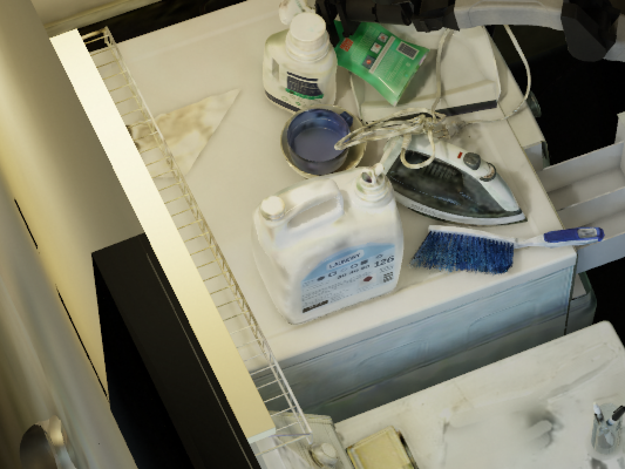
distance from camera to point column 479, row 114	4.77 m
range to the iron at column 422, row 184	4.62 m
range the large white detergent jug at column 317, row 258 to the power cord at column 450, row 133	0.43 m
